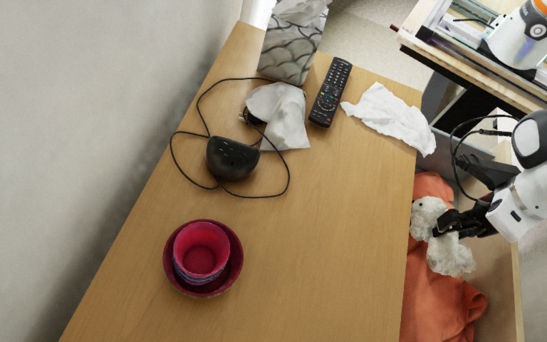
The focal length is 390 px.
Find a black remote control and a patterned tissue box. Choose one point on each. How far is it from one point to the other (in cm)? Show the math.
Black remote control: pixel (337, 68), depth ≈ 88.7 cm
Patterned tissue box: pixel (284, 47), depth ≈ 78.9 cm
Offset across the image ≈ 12.5 cm
Depth offset = 88.7 − 78.9 = 9.8 cm
Straight-line distance = √(offset across the image² + depth offset²) = √(12.5² + 9.8²) = 15.9 cm
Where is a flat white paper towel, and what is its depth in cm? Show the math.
Location: (405, 118)
Opposite edges: (361, 98), (435, 138)
Size in pixels = √((435 − 361)² + (138 − 98)²) = 84 px
Real size ≈ 20.1 cm
Distance from the camera = focal length × real size ÷ size in pixels = 390 × 20.1 ÷ 84 = 93.3 cm
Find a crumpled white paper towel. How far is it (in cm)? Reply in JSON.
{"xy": [276, 97], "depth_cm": 79.5}
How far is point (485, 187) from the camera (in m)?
1.004
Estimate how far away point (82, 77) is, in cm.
42.6
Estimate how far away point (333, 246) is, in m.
0.689
